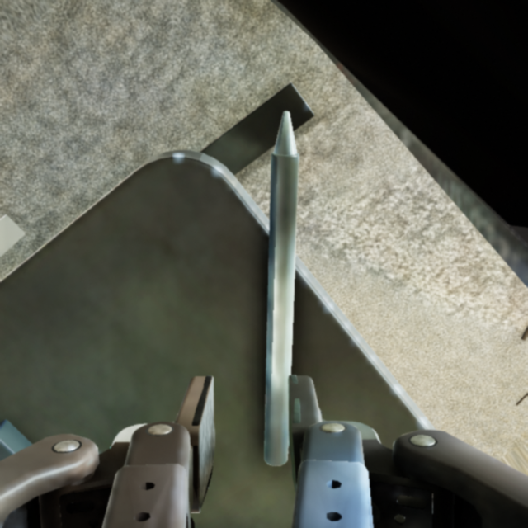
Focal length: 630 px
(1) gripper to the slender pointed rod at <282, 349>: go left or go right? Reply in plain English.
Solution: Right for the slender pointed rod.
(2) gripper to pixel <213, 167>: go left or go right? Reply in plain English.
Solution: Left for pixel <213, 167>.
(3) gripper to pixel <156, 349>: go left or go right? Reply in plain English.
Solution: Left for pixel <156, 349>.
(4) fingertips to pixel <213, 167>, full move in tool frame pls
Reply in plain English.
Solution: Move 0.015 m to the left, 0.066 m up and 0.067 m forward.
